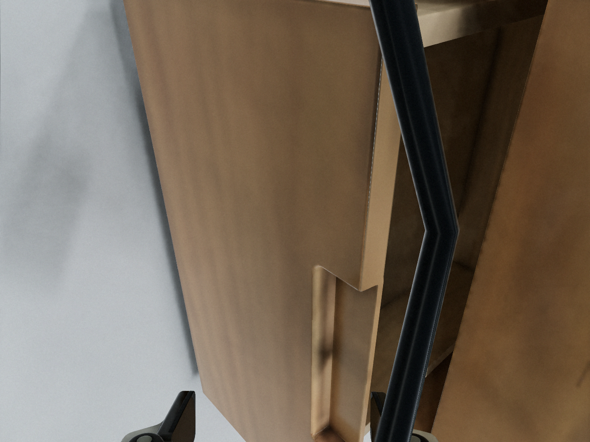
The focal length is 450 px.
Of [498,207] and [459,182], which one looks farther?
[459,182]

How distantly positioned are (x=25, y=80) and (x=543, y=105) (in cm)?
23.0

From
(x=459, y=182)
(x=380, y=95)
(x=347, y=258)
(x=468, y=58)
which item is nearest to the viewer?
(x=380, y=95)

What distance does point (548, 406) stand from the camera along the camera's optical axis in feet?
0.76

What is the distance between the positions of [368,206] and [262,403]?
0.18 m

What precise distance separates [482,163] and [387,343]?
0.19 m

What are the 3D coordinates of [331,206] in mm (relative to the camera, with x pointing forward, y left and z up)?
(154, -13, 5)

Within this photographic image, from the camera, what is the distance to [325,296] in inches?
7.43

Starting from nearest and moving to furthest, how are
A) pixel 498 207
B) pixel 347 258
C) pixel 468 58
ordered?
pixel 347 258 < pixel 498 207 < pixel 468 58

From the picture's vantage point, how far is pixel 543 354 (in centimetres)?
22.3

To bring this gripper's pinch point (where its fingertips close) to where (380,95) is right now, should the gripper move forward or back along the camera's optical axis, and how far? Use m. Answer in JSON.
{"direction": "back", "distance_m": 0.083}

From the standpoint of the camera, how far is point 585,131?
0.563 ft

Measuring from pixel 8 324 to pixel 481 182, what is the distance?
1.279 feet

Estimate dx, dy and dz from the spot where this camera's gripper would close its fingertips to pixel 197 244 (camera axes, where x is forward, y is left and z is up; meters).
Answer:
(0.051, 0.051, 0.070)

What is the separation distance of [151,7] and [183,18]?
2.5 centimetres

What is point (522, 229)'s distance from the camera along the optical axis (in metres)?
0.21

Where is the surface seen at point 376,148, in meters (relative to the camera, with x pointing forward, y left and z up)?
(0.131, -0.024, 0.021)

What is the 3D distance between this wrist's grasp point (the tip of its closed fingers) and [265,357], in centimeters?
4.3

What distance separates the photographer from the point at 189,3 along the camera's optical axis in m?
0.17

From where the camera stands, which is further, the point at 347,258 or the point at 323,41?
the point at 347,258

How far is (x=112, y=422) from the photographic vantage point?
0.34m

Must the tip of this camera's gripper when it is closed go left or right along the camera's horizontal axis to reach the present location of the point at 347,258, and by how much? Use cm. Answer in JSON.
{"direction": "right", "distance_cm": 2.4}

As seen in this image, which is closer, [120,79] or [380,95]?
[380,95]

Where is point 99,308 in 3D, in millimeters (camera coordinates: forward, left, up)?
(290, 126, -57)

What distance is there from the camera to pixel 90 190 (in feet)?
0.83

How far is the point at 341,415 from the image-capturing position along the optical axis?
9.05 inches

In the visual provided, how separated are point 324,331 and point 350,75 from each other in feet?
0.39
